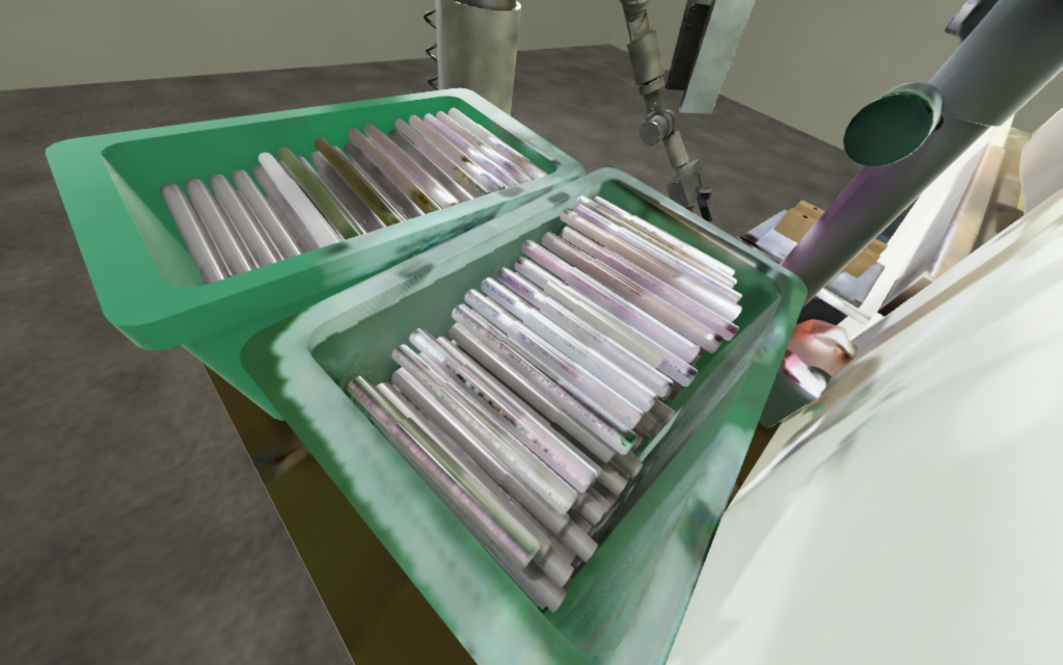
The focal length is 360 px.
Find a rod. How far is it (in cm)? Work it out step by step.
Location: (565, 455)
Opposite edges: (411, 333), (590, 483)
Size in the image = √((590 - 411)² + (483 - 333)²) = 234 px
Actual size ≈ 12.6 cm
Distance from the camera = focal length × actual size / size in the image = 360 × 12.6 / 234 = 19.4 cm
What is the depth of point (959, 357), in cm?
19.5
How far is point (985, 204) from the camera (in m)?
0.477
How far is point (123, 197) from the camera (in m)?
0.206
